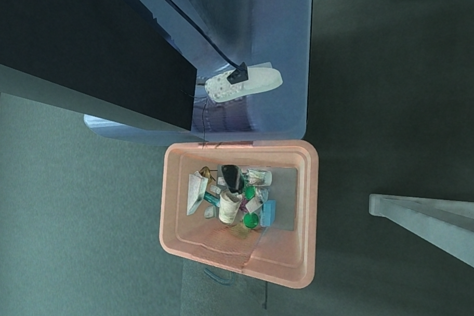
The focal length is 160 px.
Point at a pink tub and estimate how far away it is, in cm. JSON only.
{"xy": [274, 228], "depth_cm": 55.2}
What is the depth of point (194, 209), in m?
0.523
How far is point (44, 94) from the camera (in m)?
0.204
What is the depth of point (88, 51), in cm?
18.6
